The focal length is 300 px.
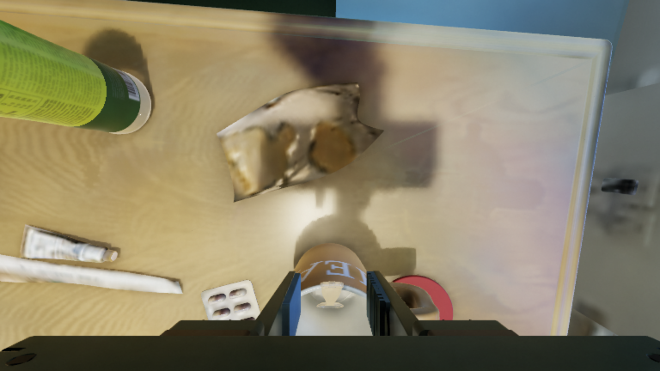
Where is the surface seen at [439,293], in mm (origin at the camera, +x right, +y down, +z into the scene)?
(120, 118, 325)

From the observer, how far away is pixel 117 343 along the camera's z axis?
0.068 m

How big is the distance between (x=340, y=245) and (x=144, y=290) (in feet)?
0.723

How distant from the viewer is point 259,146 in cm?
29.9

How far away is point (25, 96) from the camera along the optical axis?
185mm

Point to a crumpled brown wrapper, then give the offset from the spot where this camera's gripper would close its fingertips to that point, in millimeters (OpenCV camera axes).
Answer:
(320, 135), offset (-11, -109, 125)

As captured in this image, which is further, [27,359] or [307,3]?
[307,3]

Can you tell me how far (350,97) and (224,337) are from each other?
0.841 ft

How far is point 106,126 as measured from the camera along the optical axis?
0.268 metres

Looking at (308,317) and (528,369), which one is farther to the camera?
(308,317)

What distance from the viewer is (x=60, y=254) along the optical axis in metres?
0.315

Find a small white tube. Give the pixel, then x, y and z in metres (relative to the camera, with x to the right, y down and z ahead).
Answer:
(32, 247), at (-0.318, 0.067, 0.316)

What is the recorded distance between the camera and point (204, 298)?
328mm

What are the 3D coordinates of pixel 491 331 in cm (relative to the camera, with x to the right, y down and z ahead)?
(4.3, 3.9, 8.0)

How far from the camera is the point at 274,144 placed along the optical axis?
0.299 m

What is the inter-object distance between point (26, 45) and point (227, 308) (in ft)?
0.905

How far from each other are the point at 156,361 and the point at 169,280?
30.4 centimetres

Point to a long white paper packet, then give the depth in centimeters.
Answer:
(77, 274), 32.2 centimeters

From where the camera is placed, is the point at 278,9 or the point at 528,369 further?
the point at 278,9

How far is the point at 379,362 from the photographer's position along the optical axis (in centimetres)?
6.1

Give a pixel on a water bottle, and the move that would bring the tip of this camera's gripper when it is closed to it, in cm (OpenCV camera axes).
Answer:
(102,88), offset (-18.7, -13.8, 7.6)
